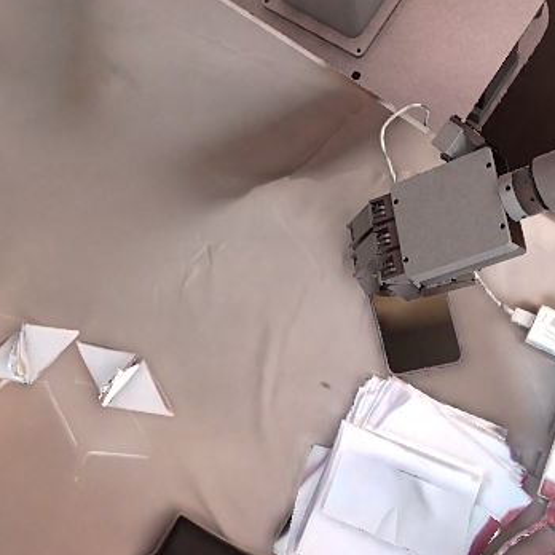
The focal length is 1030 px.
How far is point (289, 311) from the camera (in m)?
1.123
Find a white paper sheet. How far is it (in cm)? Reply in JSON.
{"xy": [378, 488], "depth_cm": 103.1}
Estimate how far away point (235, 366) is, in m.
1.126
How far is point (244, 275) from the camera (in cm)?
114.6
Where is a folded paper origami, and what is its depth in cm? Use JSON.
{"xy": [35, 354], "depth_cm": 118.9}
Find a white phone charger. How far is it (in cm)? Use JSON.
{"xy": [549, 324], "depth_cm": 102.8}
